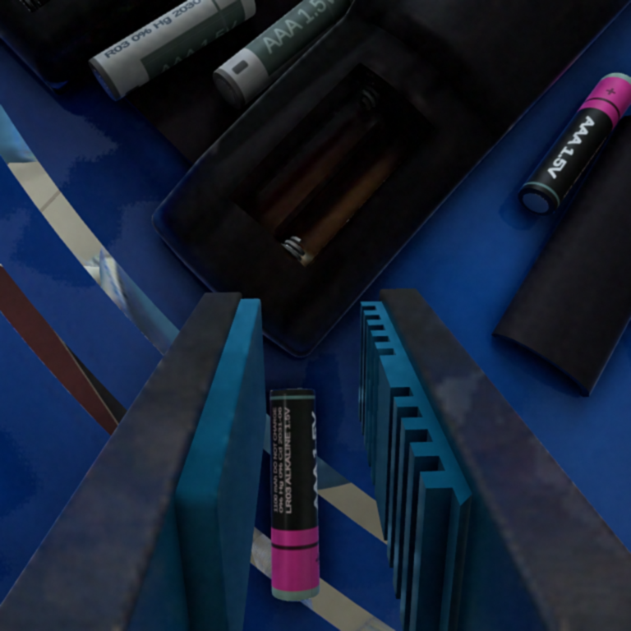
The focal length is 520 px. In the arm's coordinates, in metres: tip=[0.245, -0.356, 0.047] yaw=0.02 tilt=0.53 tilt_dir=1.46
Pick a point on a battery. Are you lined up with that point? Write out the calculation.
Battery: pixel (135, 66)
Where the gripper would land: (296, 375)
Error right in the picture ≈ -0.038 m
Error up in the picture ≈ 0.073 m
Picture right, in the arm's axes = (cos(yaw), sin(yaw)) = (cos(0.02), sin(0.02)) = (1.000, 0.020)
Picture up, in the arm's axes = (-sin(yaw), cos(yaw)) = (-0.020, 1.000)
Move = error right × picture right + error up × picture up = -0.038 × (1.000, 0.020) + 0.073 × (-0.020, 1.000) = (-0.039, 0.072) m
Goal = tip + move = (0.245, -0.356) + (-0.039, 0.072) = (0.206, -0.284) m
Distance to move = √((-0.039)² + 0.072²) = 0.082 m
Lined up (within 0.02 m)? 0.082 ≥ 0.02, so no
